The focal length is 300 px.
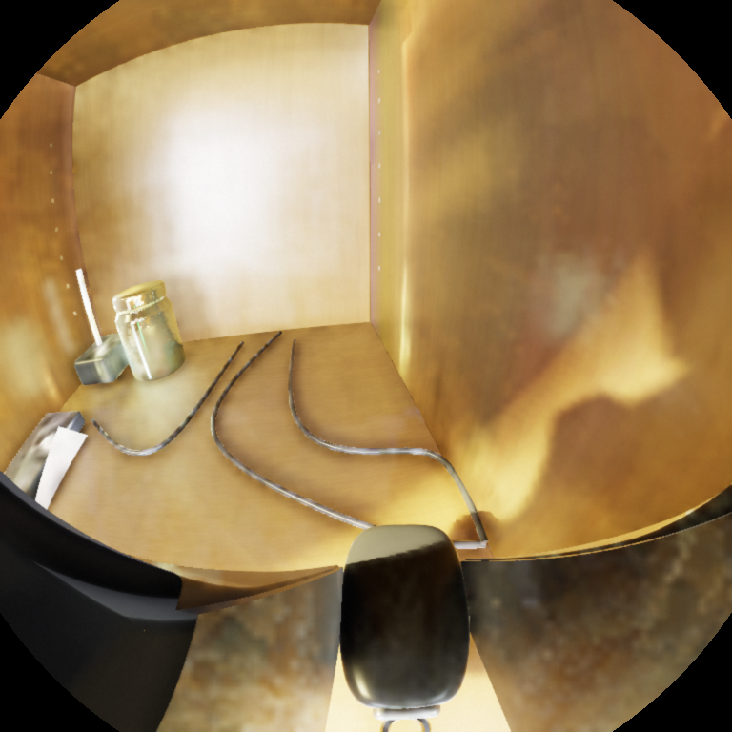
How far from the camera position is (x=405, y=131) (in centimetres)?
15.5

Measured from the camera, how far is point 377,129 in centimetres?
21.2

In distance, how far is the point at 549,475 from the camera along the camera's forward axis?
0.079 m

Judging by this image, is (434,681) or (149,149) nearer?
(434,681)

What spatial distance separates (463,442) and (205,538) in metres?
0.136

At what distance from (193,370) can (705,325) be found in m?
0.314

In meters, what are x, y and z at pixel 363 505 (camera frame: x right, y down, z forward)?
(-0.001, 0.069, 0.140)

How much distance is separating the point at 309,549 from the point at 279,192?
11.41 inches

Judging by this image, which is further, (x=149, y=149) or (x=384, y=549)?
(x=149, y=149)

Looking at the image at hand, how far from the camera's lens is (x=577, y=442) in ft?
0.223

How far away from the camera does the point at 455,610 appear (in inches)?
2.14

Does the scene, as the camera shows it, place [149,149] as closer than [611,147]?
No

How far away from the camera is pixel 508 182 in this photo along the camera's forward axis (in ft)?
0.265

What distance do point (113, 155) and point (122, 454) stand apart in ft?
0.969

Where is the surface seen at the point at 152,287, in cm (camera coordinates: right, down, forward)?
(-18.3, -6.8, 21.1)

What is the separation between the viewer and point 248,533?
0.401ft

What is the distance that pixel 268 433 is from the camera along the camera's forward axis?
18.5cm
